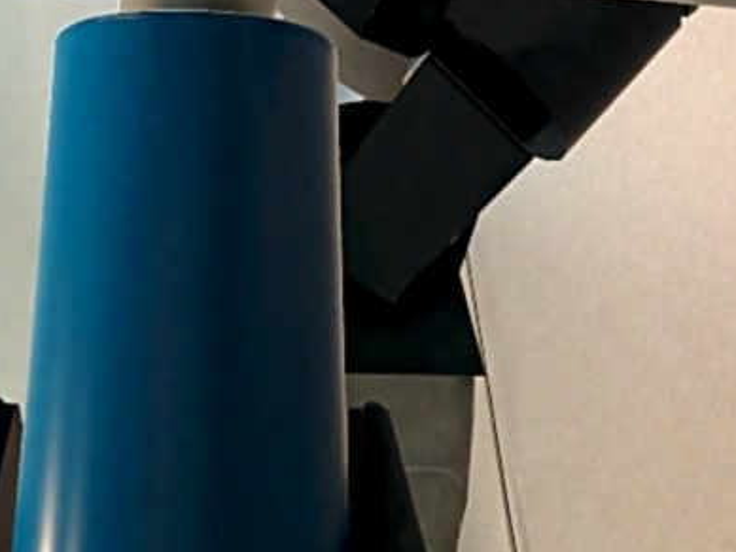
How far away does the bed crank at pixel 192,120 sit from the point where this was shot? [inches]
4.4 inches
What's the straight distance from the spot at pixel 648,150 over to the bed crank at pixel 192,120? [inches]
53.5 inches
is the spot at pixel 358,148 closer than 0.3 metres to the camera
No
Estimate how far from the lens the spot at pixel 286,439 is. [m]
0.111 metres
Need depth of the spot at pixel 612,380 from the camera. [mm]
1536 millimetres
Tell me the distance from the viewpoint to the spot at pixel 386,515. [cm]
12.0 centimetres
